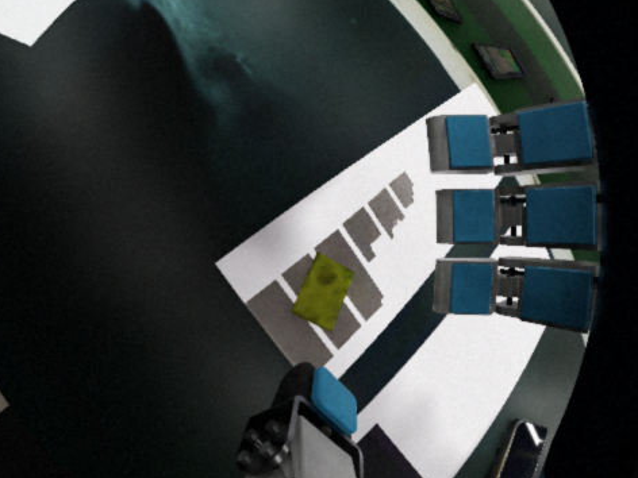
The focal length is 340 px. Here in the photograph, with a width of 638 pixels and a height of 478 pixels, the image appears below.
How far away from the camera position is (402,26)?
0.272m

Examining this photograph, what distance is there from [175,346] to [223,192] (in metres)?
0.082

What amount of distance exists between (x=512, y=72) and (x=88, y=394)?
0.522m

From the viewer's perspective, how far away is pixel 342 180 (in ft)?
0.667

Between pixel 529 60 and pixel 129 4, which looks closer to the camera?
pixel 129 4

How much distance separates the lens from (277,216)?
0.182 metres

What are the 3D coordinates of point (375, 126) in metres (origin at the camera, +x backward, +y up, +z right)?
(-0.226, 0.079, 0.040)

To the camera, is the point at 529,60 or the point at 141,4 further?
the point at 529,60

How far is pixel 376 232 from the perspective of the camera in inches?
8.13

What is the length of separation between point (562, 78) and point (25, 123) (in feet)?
2.609

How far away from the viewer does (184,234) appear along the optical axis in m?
0.159

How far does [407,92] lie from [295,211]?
0.489ft

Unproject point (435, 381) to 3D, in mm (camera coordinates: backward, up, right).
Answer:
(-207, -97, 80)

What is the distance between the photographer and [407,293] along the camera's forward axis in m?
0.209

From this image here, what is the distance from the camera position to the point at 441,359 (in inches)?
8.34

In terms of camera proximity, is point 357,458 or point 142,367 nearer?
point 357,458

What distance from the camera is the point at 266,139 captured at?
0.617ft
